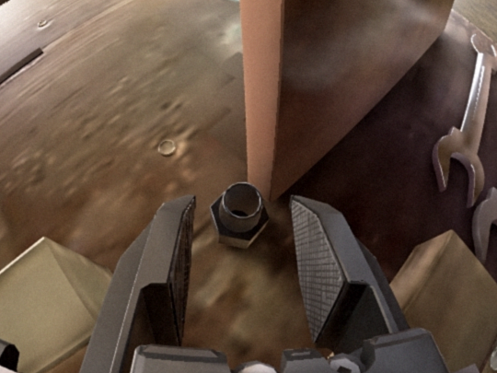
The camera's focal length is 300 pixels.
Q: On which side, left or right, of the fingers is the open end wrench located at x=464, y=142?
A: right
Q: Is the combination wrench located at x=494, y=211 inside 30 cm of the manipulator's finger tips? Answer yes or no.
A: yes
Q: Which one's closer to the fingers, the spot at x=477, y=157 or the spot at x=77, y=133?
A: the spot at x=77, y=133
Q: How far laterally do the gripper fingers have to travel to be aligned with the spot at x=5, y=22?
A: 22.8 cm to the left
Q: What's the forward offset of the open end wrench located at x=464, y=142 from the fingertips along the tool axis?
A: about 5.1 cm
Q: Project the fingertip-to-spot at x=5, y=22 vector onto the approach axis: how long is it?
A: about 16.3 cm
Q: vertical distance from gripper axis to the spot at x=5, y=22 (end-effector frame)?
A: 8.4 cm up
